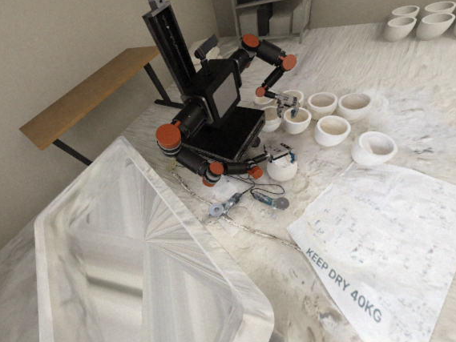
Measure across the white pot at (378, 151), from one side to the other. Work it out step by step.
Actual size ≈ 24.4 cm
Opposite edges: (374, 131), (374, 165)
Size in pixels = 165 − 131 = 34 px
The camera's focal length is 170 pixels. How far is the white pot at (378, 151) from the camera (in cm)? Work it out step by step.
Depth = focal length × actual size / size in pixels = 170 × 24.4 / 34 = 122.0 cm
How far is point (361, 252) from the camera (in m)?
0.970
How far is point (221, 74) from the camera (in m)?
0.962
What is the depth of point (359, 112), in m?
1.313
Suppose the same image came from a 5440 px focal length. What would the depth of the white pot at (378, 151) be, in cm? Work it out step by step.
Depth = focal length × actual size / size in pixels = 5440 × 24.4 / 34 = 3904.0 cm
